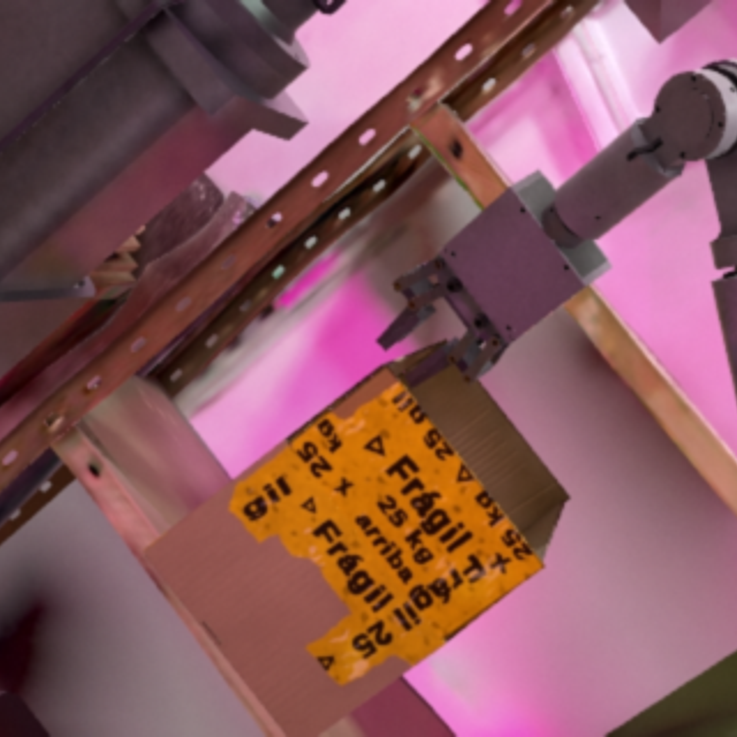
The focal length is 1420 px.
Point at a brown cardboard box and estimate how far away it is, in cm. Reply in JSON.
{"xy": [381, 514], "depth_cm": 114.3}
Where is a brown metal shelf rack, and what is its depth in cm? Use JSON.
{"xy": [164, 461], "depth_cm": 138.4}
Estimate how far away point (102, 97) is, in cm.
62.8
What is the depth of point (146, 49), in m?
0.622
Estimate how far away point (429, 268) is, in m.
1.099
